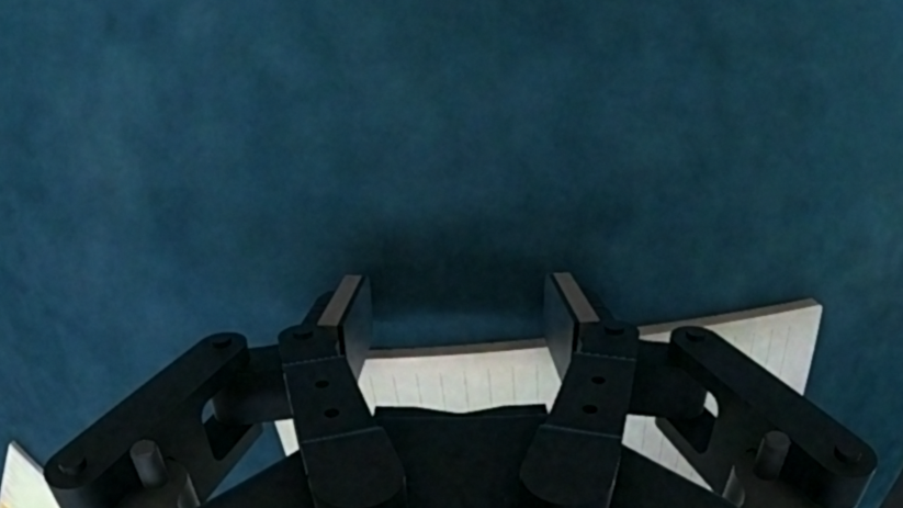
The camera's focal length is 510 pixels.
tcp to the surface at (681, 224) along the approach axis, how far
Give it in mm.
~7 mm

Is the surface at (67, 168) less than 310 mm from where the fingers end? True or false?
true

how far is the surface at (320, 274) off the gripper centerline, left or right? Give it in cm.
left: 4.5 cm

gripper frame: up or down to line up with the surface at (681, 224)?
up

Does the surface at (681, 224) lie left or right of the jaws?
right

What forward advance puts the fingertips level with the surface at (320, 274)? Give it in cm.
~1.2 cm

